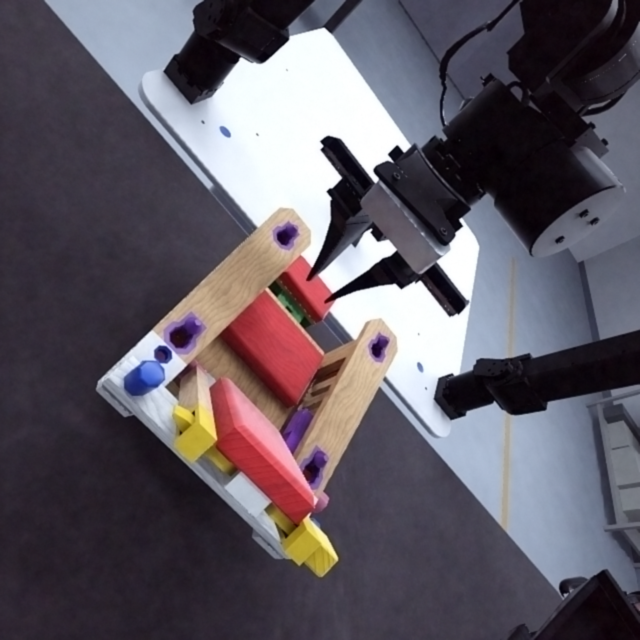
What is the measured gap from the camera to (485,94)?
0.979 ft

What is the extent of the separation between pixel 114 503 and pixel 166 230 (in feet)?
0.937

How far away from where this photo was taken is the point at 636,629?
0.263m

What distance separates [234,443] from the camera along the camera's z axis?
0.754 feet

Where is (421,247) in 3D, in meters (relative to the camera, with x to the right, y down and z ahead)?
(0.061, -0.044, 0.275)

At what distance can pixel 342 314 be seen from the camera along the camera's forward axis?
0.660m

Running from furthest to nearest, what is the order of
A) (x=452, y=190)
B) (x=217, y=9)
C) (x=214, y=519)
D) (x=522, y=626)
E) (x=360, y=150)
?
(x=360, y=150)
(x=217, y=9)
(x=214, y=519)
(x=522, y=626)
(x=452, y=190)

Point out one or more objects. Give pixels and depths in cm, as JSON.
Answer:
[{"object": "red rectangular block", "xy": [238, 427], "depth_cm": 23.1}, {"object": "long flat wooden plank", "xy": [212, 291], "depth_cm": 35.1}, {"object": "peg", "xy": [138, 375], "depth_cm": 25.6}]

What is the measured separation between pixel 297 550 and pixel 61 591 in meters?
0.197

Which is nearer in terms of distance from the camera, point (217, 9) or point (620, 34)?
point (620, 34)

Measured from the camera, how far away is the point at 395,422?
2.192 ft

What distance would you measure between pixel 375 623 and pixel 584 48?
1.784ft

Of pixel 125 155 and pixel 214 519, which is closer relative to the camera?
pixel 214 519

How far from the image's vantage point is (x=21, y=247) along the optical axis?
0.390 metres

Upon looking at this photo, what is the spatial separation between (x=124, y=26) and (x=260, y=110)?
4.754ft

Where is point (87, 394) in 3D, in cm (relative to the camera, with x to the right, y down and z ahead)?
(-19.3, 6.2, 38.0)

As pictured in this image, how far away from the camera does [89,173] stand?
468mm

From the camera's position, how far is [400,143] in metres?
1.132
